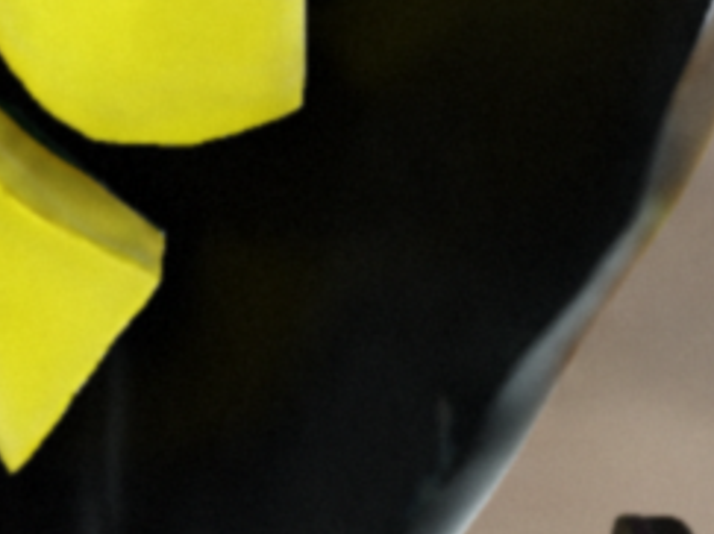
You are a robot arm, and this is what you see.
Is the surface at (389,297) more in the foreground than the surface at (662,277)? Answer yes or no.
Yes

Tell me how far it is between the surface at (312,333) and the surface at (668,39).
Straight line: 9.4 cm.

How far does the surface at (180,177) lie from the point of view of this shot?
Depth: 25.9 cm.

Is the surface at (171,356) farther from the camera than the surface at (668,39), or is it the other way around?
The surface at (171,356) is more distant.

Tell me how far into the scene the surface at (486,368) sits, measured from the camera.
Its depth is about 21.2 cm.

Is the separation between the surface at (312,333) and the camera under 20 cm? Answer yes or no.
No

